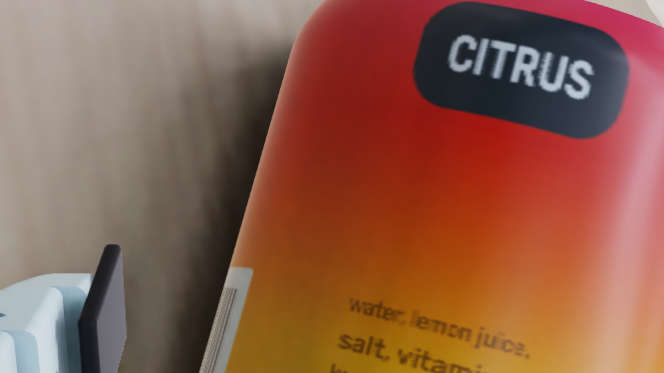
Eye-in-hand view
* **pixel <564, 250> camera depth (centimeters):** 13.4
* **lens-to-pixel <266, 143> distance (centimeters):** 16.2
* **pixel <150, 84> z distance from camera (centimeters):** 17.2
